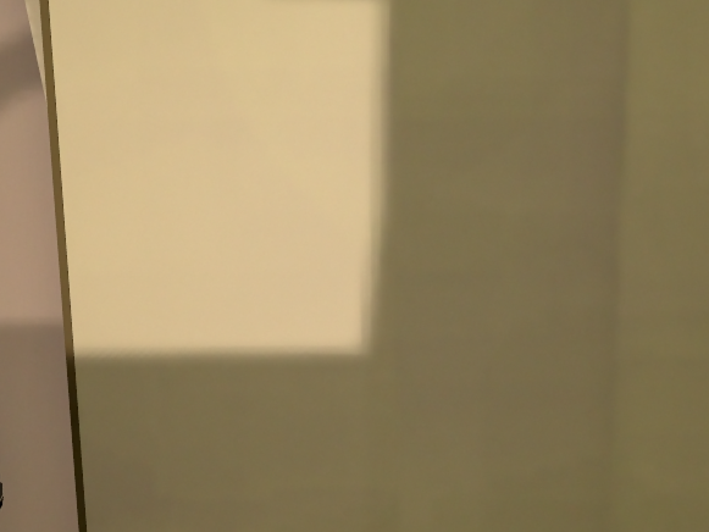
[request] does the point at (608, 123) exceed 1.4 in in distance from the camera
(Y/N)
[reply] Y
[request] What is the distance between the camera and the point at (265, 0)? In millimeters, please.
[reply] 71 mm.
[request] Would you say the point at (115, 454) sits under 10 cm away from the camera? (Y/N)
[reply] Y
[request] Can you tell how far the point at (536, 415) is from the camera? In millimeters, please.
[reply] The depth is 78 mm.
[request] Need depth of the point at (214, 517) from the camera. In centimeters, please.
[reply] About 7.7 cm from the camera.
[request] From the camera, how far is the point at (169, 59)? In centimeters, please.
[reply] The camera is 7.1 cm from the point at (169, 59).
